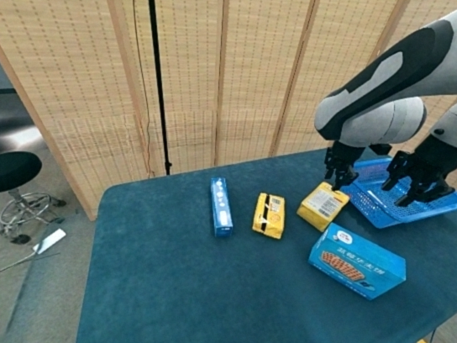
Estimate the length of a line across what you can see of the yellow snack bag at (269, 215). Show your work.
True span: about 9.2 cm
Edges: (255, 212), (283, 218)
Span in pixels = sqrt((283 - 255)^2 + (218 - 212)^2) = 29 px
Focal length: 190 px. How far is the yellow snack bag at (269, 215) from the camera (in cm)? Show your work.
Distance = focal length * true span / span in pixels = 190 * 9.2 / 29 = 60.3 cm
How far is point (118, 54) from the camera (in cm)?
94.4
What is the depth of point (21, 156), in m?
1.206
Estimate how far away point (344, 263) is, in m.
0.472
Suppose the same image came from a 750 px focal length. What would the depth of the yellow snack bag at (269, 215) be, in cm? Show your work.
Distance = focal length * true span / span in pixels = 750 * 9.2 / 29 = 237.9 cm
